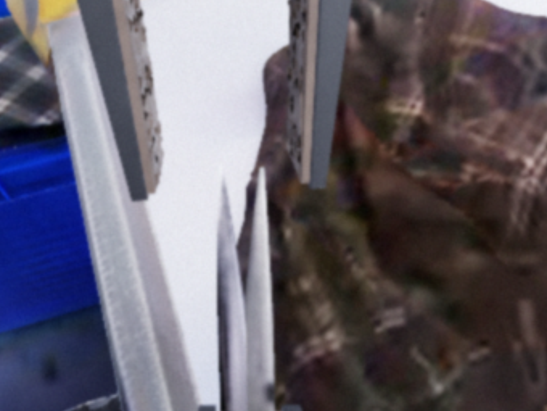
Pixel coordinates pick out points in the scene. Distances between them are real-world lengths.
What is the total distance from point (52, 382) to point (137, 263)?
85.1cm

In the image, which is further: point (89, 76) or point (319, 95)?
point (89, 76)

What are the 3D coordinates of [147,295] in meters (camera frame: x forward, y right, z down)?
(0.227, -0.067, 0.048)

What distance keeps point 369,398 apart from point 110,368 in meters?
0.873

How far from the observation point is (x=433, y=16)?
337 mm

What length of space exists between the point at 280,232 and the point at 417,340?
87mm

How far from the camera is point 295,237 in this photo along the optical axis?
0.792ft

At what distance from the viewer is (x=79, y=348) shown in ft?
3.084

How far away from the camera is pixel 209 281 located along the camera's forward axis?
234 millimetres

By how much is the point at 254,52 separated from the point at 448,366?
24.3cm

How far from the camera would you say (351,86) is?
0.980ft

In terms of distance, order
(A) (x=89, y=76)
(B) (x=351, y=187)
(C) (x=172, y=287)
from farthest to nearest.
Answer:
(A) (x=89, y=76) > (B) (x=351, y=187) > (C) (x=172, y=287)

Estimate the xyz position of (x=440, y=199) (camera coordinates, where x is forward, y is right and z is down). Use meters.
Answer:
(0.256, 0.091, -0.003)

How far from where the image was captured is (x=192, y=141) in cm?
28.6

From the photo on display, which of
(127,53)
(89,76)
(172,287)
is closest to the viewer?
(127,53)

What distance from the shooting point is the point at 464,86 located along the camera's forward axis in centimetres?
30.3

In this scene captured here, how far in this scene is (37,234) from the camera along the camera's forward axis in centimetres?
68.0

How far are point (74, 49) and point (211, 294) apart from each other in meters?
0.219

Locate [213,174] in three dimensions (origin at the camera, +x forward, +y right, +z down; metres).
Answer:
(0.272, -0.038, -0.018)

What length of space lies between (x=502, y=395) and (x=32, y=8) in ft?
1.453

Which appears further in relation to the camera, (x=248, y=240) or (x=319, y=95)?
(x=248, y=240)

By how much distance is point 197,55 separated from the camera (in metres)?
0.329
